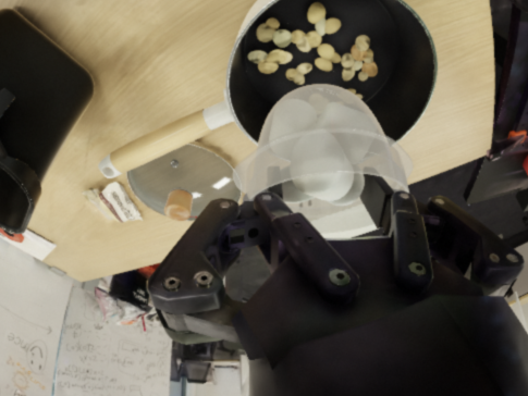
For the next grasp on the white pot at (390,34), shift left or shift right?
right
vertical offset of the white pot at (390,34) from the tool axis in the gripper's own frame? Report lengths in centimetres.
10 cm up
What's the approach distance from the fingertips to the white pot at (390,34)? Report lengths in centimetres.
around 11 cm
